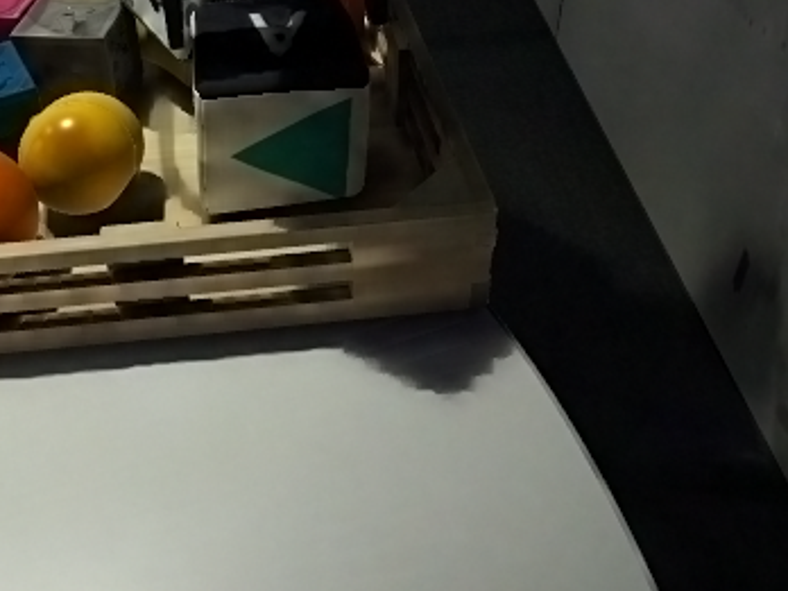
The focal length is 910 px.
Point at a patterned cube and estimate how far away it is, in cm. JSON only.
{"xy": [259, 89], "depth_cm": 38.5}
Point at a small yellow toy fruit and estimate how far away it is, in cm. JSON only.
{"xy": [91, 132], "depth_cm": 40.6}
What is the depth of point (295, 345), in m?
0.376
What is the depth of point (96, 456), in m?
0.338
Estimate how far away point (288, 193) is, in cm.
42.7
